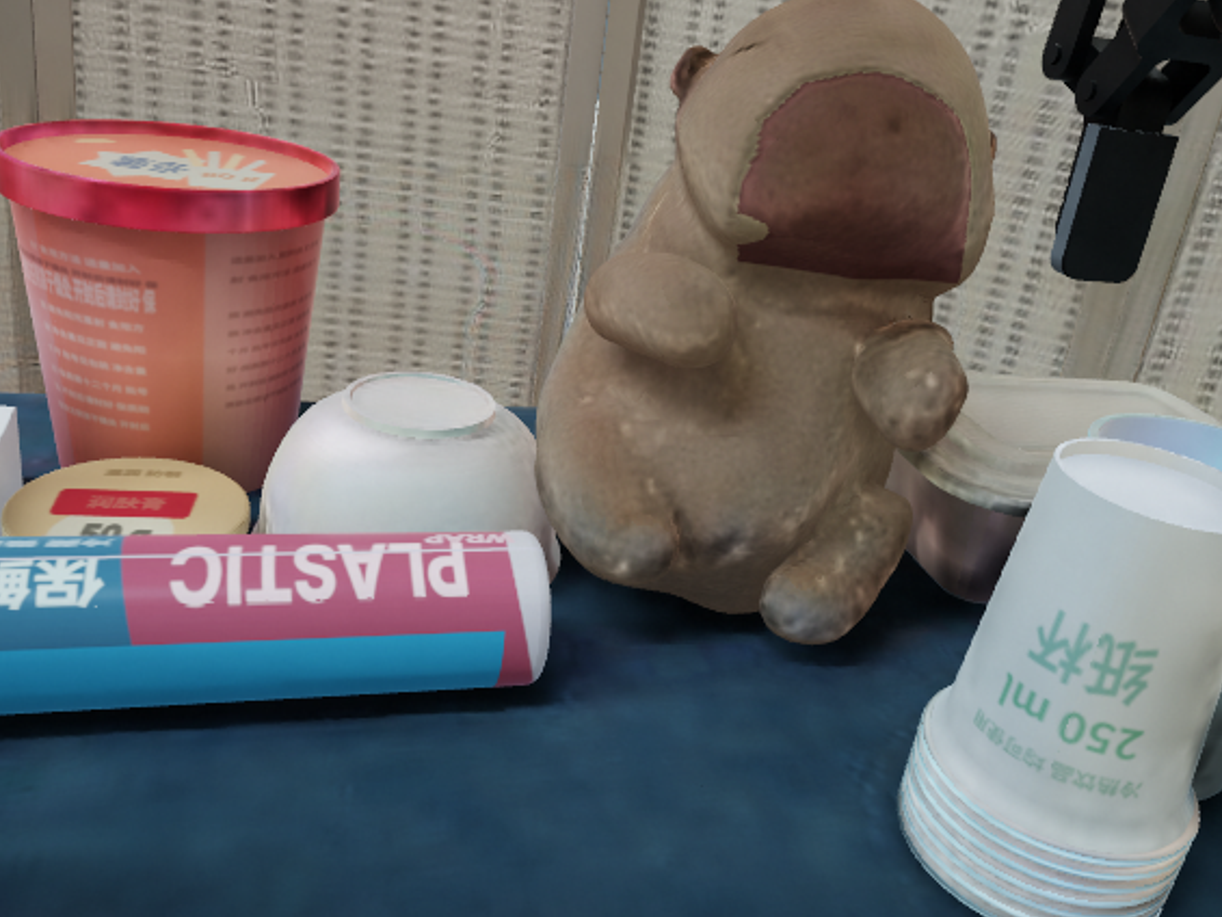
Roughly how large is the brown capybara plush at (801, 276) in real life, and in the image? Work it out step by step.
Actual size ≈ 19.8 cm
Edge pixels: (672, 594), (913, 0)
Apparent size = sqrt((913 - 672)^2 + (594 - 0)^2) = 641 px
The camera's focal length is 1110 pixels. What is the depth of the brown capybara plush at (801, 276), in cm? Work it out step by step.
Depth = focal length * actual size / apparent size = 1110 * 19.8 / 641 = 34.3 cm
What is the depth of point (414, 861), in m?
0.272
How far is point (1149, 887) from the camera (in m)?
0.273
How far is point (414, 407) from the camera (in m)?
0.380
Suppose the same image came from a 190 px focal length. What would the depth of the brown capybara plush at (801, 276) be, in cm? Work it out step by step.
Depth = focal length * actual size / apparent size = 190 * 19.8 / 641 = 5.9 cm
